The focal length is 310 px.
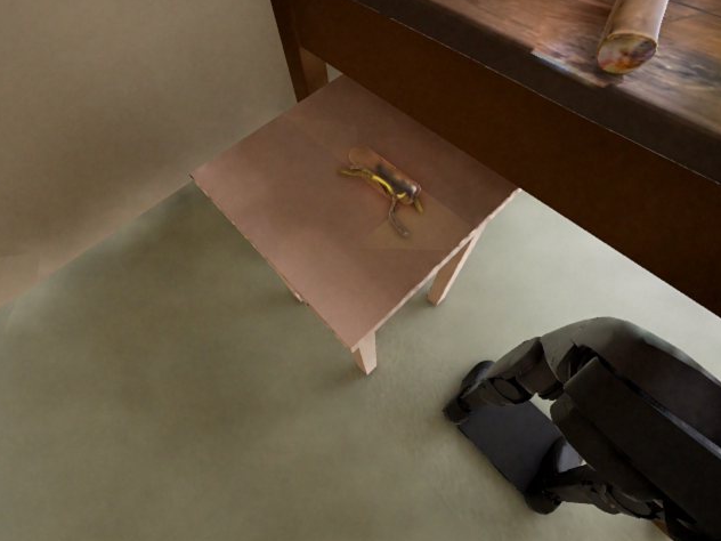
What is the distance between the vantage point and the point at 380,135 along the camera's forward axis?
512mm

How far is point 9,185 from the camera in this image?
33.86 inches

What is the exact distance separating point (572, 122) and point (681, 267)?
180 mm

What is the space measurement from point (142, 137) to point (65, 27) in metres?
0.309

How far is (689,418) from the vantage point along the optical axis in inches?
8.37

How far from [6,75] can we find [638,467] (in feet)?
4.266

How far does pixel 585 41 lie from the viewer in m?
0.238

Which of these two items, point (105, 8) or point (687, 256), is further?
point (105, 8)

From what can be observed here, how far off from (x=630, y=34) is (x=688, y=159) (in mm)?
92

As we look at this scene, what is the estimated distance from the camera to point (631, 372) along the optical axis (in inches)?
9.40

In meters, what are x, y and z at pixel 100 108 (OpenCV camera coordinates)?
(-0.753, -0.467, 0.890)

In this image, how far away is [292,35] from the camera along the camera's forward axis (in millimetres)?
521

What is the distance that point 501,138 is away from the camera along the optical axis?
36.1 cm

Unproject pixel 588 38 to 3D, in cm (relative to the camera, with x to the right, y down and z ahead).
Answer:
(17.6, -17.9, 24.0)

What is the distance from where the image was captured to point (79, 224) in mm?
1053

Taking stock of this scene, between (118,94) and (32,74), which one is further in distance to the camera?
(118,94)
